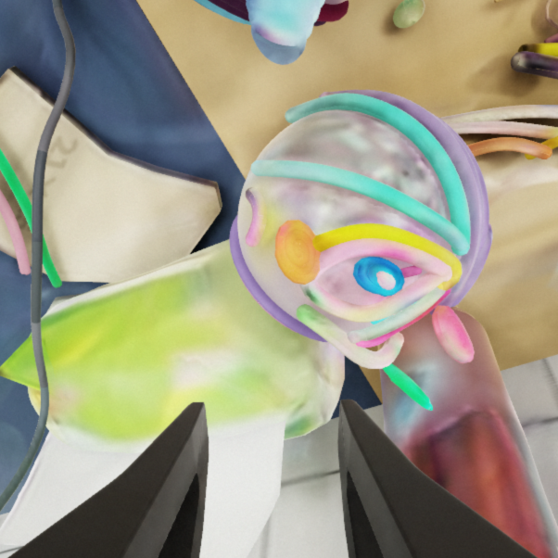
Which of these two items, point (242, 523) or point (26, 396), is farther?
point (26, 396)

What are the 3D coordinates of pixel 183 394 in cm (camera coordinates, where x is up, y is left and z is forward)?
(-6.0, 5.0, 27.6)

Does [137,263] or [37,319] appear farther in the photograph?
[137,263]

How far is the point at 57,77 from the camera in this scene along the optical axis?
0.867ft

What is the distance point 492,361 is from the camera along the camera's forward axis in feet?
0.966

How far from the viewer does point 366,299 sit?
198mm

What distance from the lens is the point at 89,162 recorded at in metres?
0.281

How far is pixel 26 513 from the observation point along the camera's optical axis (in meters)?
0.290

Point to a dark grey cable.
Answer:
(36,278)

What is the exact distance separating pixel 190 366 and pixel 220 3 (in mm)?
172

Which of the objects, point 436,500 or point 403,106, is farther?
point 403,106

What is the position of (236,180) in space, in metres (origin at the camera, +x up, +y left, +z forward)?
(0.054, 0.023, 0.289)

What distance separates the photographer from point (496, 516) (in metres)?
0.207

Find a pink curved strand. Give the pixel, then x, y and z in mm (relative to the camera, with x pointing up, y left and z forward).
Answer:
(23, 254), at (14, 151, 316)

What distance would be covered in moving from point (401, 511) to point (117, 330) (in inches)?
9.52

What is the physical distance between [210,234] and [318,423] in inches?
4.86

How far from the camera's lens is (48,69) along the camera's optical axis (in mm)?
262

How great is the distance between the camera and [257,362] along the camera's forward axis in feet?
0.860

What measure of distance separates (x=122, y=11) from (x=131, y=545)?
0.244 m
